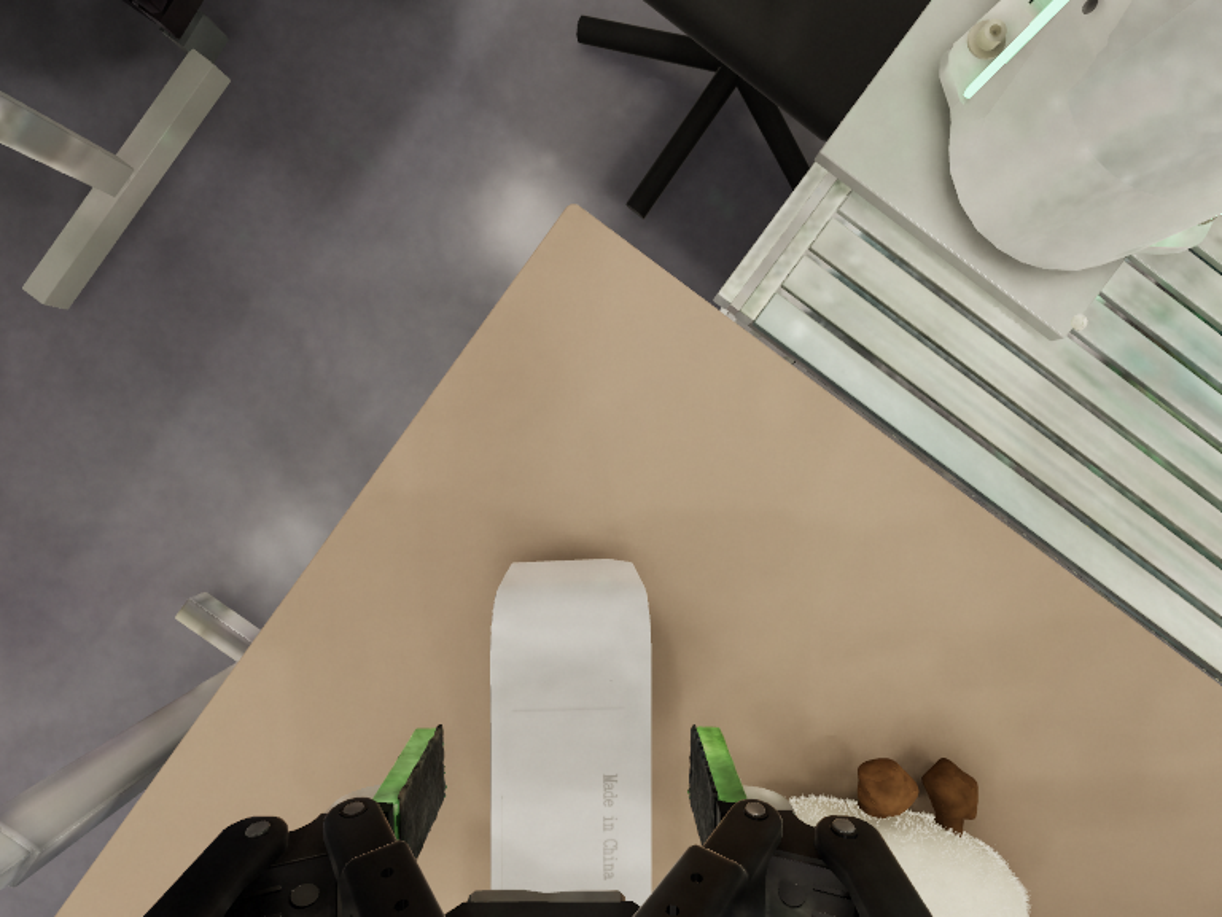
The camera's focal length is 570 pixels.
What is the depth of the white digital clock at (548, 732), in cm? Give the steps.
Physical span: about 4.6 cm
Edges: (490, 732), (650, 732)
Span in the image = 650 - 490 = 160 px
Distance = focal length * physical span / span in the image = 570 * 4.6 / 160 = 16.4 cm
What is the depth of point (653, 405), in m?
0.227
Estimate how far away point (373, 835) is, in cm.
12.2
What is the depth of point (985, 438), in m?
0.372
